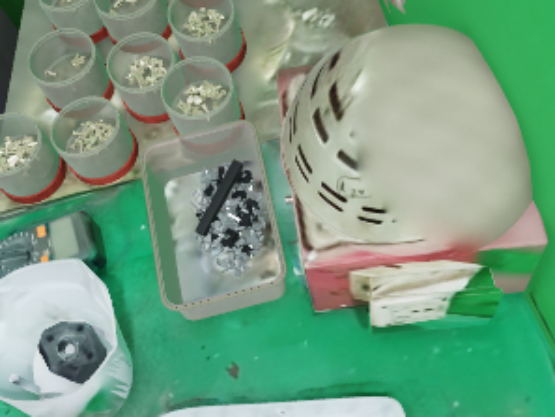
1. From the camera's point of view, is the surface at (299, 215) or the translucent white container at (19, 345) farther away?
Of the translucent white container at (19, 345) and the surface at (299, 215), the one farther from the camera is the translucent white container at (19, 345).
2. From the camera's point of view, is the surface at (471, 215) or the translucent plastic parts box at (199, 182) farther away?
Of the translucent plastic parts box at (199, 182) and the surface at (471, 215), the one farther from the camera is the translucent plastic parts box at (199, 182).
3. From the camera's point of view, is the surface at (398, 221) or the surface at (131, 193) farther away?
Of the surface at (131, 193) and the surface at (398, 221), the one farther from the camera is the surface at (131, 193).
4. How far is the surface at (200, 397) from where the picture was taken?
In camera coordinates, the surface at (200, 397) has a depth of 737 mm.
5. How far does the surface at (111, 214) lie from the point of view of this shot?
The camera depth at the surface at (111, 214) is 840 mm.
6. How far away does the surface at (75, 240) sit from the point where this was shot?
In this image, the depth of the surface at (75, 240) is roughly 787 mm.
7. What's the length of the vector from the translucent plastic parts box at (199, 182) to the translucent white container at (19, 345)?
Taking depth into account, the translucent plastic parts box at (199, 182) and the translucent white container at (19, 345) are 251 mm apart.
